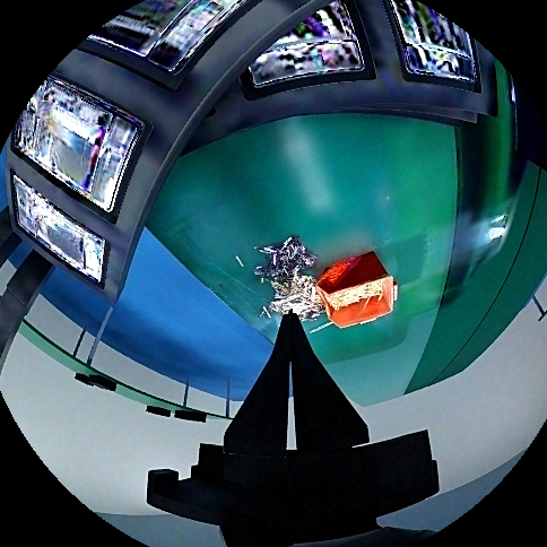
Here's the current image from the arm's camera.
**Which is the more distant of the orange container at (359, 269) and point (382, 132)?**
the orange container at (359, 269)

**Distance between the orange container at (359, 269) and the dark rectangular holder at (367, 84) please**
approx. 27.1 centimeters

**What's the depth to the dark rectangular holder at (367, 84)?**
approx. 8.4 centimeters

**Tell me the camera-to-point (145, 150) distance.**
approx. 9.3 centimeters

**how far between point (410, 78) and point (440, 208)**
approx. 25.8 centimeters

